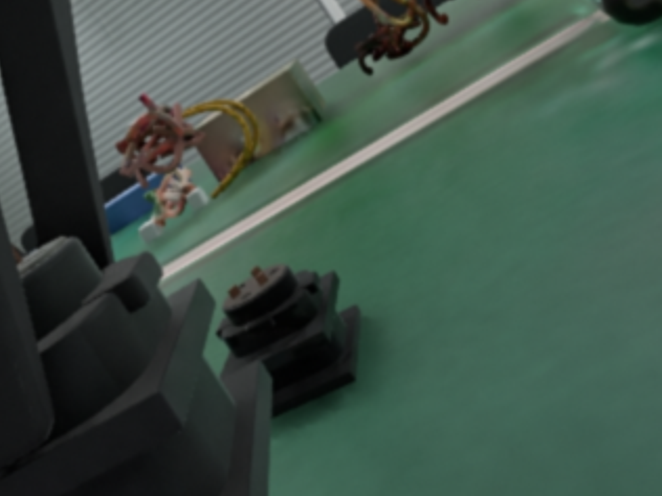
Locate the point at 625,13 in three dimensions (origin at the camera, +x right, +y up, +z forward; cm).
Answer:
(14.6, 12.3, 42.9)

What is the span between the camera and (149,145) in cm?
67.5

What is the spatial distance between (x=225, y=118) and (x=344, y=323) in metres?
0.607

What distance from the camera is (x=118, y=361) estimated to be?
79 mm

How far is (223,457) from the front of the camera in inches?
3.49

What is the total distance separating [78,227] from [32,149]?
0.042 ft

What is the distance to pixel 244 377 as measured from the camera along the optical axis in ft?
0.367

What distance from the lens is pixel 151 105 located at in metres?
0.668

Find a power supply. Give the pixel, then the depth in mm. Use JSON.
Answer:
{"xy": [288, 116], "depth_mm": 852}

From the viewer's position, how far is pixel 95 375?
76 millimetres

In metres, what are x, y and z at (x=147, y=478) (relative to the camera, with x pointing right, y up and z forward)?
(-0.019, -0.024, 0.079)

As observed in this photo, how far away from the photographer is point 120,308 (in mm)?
82

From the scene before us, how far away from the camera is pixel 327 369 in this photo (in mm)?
261
